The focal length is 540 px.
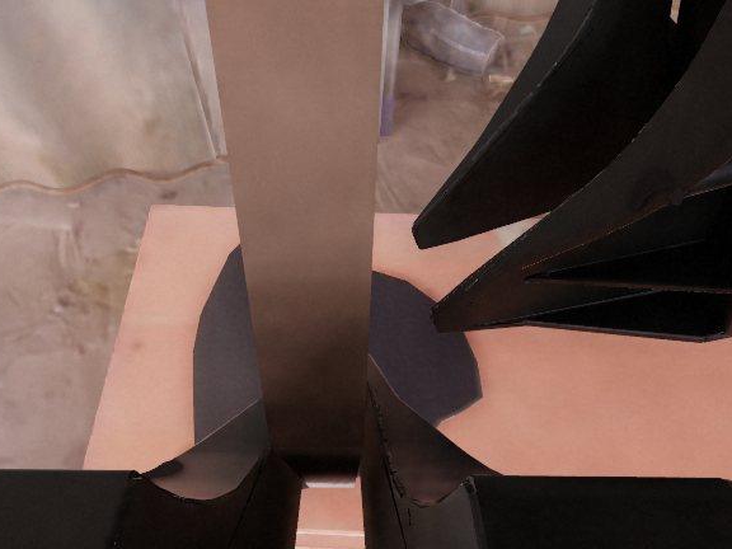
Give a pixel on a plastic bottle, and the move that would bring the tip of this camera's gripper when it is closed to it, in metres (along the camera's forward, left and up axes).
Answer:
(432, 33), offset (0.354, -0.070, 0.240)

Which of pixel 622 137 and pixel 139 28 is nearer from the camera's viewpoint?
pixel 622 137

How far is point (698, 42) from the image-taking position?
13.1cm

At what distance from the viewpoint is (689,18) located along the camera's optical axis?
0.132 metres

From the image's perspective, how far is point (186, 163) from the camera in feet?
1.426

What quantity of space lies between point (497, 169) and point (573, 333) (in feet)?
0.269

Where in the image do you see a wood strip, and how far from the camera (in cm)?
[276, 80], 4.2 cm

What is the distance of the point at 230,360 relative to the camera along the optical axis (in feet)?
0.656

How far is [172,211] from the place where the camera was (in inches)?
9.23

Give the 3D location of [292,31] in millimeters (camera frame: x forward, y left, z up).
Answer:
(40, 5, 18)

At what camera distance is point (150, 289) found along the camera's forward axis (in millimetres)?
216

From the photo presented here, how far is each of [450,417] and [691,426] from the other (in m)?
0.087

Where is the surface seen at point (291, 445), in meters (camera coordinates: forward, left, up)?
(0.073, 0.010, -0.023)

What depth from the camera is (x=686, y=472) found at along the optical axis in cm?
19.0

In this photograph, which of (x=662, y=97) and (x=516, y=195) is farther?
(x=516, y=195)

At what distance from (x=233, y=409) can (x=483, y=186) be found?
0.116 metres

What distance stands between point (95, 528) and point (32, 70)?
15.90 inches

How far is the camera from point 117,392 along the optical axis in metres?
0.195

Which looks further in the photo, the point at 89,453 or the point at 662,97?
the point at 89,453
